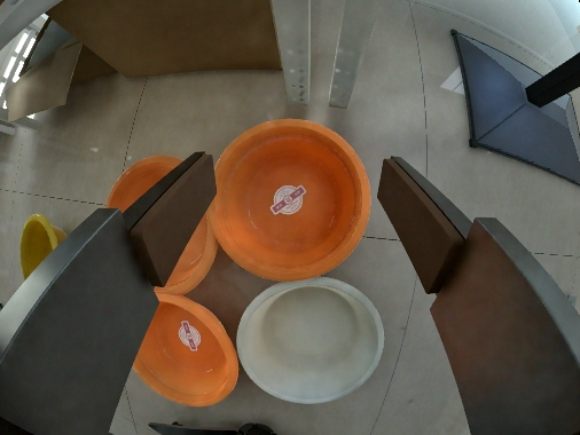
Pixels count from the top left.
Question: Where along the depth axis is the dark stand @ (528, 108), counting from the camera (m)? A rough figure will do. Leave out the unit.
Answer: 0.45

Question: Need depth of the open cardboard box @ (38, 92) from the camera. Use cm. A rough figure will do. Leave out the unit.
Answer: 43

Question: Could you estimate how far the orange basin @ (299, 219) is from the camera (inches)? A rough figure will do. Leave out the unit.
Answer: 22

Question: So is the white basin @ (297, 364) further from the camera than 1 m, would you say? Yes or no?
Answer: No.

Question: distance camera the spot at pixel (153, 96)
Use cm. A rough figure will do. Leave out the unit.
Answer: 59

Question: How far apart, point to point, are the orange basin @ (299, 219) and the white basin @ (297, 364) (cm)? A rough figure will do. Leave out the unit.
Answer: 35

